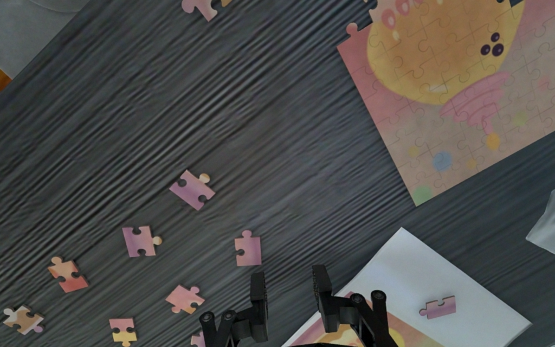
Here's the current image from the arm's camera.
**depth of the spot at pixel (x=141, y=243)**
7.0 inches

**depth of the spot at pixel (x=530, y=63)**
6.1 inches

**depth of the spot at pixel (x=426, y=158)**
6.7 inches

